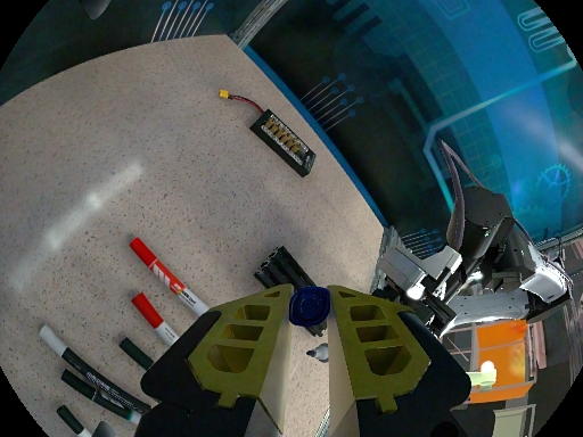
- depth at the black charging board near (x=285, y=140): 41 cm
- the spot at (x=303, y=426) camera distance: 25 cm
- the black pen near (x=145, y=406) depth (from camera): 14 cm
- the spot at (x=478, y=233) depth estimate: 16 cm
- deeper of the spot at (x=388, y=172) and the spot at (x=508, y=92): the spot at (x=388, y=172)
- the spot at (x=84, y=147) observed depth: 18 cm
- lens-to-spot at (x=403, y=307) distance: 6 cm
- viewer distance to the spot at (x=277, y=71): 52 cm
